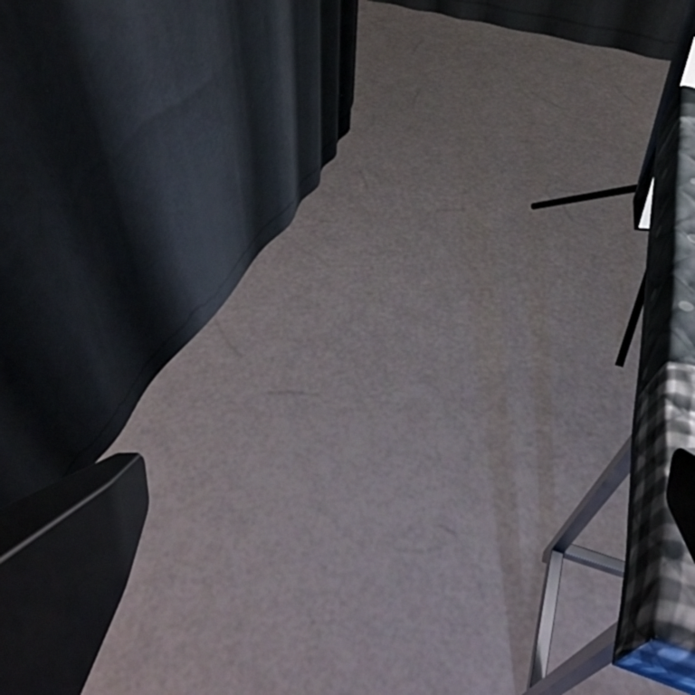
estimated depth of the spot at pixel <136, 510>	10.5 cm
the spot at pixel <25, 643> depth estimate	7.5 cm
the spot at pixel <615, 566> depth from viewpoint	103.7 cm
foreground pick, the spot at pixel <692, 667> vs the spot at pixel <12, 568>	the spot at pixel <12, 568>
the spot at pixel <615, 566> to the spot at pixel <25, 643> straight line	110.7 cm
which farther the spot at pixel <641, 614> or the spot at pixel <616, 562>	the spot at pixel <616, 562>
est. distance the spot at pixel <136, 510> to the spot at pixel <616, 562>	108.5 cm
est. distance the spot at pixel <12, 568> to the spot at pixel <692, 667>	34.3 cm
